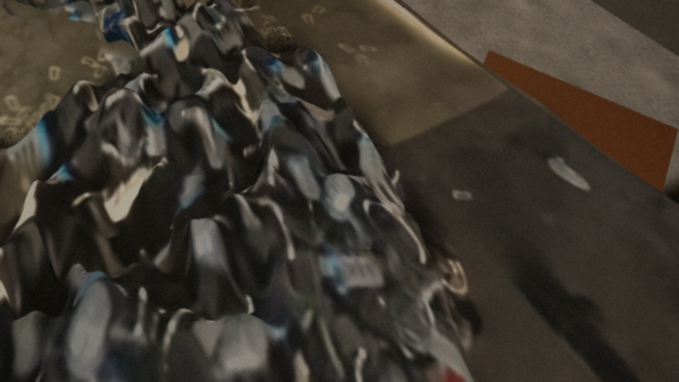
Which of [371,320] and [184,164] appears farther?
[184,164]

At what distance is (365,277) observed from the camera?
1.005ft

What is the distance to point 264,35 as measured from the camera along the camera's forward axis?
0.439 metres

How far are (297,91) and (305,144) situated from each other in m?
0.060

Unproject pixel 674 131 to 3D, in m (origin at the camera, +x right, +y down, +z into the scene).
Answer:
(0.755, -0.135, 1.363)

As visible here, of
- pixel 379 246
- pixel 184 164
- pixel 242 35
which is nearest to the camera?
pixel 379 246

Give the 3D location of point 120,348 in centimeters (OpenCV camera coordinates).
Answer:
(-9.5, 6.8, 26.2)

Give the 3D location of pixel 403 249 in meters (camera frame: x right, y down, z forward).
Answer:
(0.034, 0.031, 0.323)

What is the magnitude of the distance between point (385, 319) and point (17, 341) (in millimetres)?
165

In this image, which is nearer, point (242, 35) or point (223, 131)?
point (223, 131)

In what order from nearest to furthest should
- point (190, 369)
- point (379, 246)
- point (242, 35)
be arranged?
point (190, 369) → point (379, 246) → point (242, 35)

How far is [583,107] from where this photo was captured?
1.359 m

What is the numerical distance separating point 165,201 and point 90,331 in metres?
0.085

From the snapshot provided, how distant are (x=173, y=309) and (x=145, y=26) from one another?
0.216 meters

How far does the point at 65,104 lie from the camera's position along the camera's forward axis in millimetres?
346

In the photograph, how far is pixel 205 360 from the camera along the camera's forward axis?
26.5cm

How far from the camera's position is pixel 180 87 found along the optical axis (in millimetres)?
384

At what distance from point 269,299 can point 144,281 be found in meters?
0.060

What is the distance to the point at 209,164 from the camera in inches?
13.87

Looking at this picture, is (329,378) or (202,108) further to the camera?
(202,108)

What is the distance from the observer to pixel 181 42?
395 mm

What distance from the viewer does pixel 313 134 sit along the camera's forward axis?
367 mm
